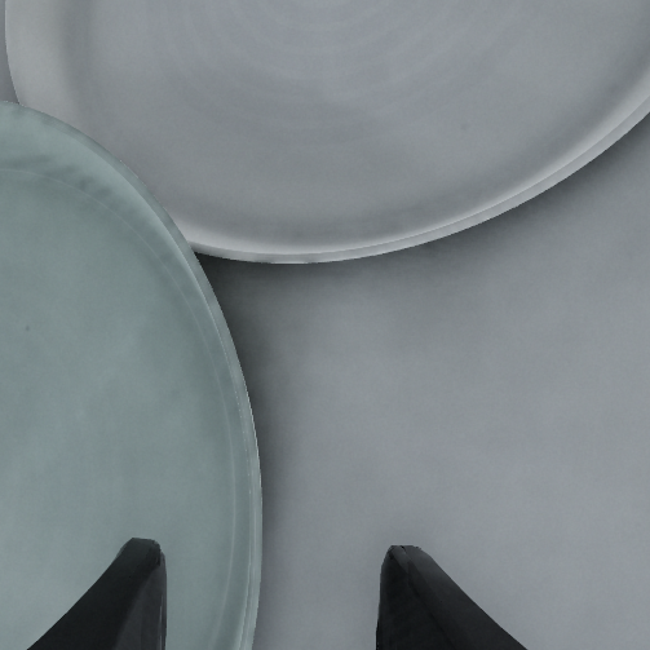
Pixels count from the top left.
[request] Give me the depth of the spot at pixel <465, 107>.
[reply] 0.173 m
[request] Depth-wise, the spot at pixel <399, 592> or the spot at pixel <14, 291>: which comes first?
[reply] The spot at pixel <399, 592>
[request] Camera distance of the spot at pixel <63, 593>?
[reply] 0.158 m
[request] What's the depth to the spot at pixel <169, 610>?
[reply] 0.150 m
